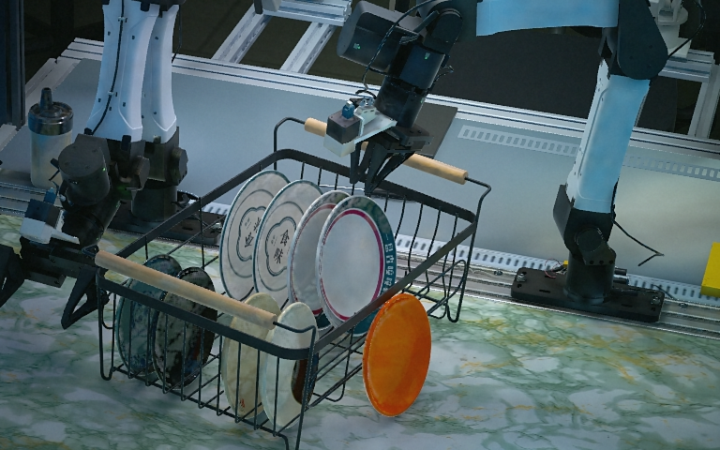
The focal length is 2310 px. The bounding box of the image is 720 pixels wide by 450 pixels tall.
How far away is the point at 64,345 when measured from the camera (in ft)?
9.519

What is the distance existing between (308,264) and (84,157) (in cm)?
31.8

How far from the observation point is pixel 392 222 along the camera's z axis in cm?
323.5

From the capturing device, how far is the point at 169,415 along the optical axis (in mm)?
2775

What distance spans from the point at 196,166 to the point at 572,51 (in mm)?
1339

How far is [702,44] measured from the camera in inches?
184.04

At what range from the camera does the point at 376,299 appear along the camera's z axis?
2.739 meters

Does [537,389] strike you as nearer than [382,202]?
Yes

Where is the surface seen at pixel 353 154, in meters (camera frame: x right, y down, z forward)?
(-0.008, -0.089, 2.902)

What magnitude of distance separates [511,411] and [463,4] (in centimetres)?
50.1

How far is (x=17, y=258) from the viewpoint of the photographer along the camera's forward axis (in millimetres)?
2874

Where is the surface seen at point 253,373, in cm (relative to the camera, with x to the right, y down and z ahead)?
(-12.9, 18.0, 278.6)

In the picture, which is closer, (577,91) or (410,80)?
(410,80)

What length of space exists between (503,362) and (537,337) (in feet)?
0.269

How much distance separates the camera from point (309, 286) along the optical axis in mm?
2947

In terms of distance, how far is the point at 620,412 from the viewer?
2843mm
